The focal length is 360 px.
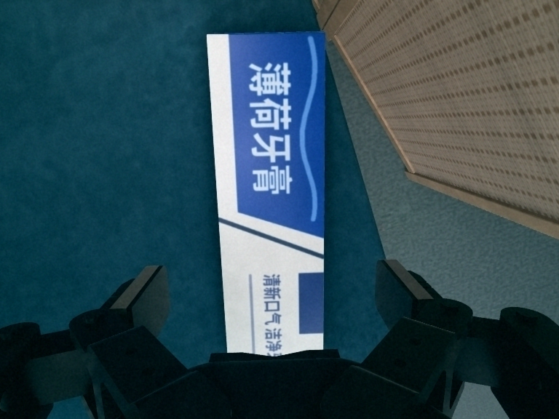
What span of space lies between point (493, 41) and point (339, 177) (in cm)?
27.0

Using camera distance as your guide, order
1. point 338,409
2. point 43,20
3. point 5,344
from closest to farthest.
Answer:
point 338,409
point 5,344
point 43,20

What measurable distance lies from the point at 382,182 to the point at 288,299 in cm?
80.9

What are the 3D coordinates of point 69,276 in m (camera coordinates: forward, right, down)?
(0.256, -0.149, 0.048)

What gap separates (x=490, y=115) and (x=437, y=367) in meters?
0.48

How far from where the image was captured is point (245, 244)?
222mm

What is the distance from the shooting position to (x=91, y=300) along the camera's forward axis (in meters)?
0.26

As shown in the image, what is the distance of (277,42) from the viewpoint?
0.20 meters

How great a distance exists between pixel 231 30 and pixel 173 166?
9.3 centimetres

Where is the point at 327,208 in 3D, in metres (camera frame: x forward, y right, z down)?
(0.250, 0.033, -0.001)

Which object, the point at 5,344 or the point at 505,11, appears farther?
the point at 505,11

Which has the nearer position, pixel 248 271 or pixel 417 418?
pixel 417 418

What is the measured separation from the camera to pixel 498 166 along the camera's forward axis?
1.702 ft

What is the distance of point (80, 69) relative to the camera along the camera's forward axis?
0.22m

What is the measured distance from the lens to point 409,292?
0.11 metres

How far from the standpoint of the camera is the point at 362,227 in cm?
25.4

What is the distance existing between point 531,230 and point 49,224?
1176 mm

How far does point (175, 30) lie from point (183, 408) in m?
0.22

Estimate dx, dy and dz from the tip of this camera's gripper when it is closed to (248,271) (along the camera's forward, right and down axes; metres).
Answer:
(0.073, -0.017, 0.010)

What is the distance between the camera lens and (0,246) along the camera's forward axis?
0.816ft

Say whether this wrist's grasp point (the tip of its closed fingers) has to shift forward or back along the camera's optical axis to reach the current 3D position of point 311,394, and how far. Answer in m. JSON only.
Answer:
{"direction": "back", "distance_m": 0.081}

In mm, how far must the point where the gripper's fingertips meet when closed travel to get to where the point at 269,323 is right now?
94

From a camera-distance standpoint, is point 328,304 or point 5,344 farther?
point 328,304

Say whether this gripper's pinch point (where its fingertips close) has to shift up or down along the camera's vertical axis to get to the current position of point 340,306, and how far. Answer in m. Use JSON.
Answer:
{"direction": "down", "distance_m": 0.043}

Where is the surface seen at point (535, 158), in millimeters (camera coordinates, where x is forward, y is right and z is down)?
(428, 305, -61)

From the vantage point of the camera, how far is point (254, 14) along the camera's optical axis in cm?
22.0

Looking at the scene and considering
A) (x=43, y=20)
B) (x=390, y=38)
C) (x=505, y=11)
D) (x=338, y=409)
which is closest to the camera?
(x=338, y=409)
